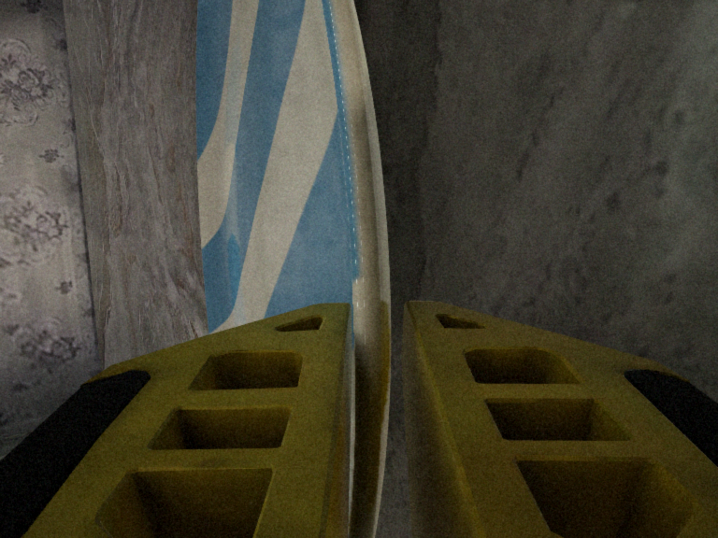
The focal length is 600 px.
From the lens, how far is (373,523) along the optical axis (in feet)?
0.268

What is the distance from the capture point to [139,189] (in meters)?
0.350

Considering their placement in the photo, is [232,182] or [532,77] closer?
[532,77]

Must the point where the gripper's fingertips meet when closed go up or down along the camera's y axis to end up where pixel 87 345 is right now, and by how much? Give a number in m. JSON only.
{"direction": "down", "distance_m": 0.061}

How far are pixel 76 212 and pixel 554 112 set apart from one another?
1.634 ft

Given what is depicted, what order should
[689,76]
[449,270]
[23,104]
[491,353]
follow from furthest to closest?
[23,104]
[449,270]
[689,76]
[491,353]

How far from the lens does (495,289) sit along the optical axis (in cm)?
13.4

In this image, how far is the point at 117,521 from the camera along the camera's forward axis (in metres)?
0.043

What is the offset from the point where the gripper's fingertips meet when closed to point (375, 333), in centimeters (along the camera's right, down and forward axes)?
(0.0, -0.2, -2.1)

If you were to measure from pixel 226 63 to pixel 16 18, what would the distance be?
14.15 inches

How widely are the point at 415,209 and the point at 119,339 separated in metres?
0.364

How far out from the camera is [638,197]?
10.4cm

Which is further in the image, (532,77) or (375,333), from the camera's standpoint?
(532,77)

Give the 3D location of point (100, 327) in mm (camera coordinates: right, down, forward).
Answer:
(-216, 49, 503)

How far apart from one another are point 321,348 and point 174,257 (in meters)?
0.265

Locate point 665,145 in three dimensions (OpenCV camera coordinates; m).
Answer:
(0.050, -0.020, 0.099)

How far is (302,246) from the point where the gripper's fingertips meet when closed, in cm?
3.9

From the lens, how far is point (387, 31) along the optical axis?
0.496 ft

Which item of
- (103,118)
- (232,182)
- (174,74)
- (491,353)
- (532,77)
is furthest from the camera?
(103,118)

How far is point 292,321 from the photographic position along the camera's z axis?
7.8cm

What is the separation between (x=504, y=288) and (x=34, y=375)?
0.528 meters

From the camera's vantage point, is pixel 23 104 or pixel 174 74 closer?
pixel 174 74

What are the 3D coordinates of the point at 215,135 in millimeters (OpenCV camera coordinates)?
(-56, -52, 235)

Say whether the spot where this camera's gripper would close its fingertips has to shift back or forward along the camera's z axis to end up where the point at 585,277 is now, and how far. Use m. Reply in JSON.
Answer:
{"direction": "forward", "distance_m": 0.020}

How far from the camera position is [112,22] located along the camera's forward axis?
347 mm

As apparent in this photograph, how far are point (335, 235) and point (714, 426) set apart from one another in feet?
0.224

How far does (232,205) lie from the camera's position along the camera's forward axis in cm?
22.2
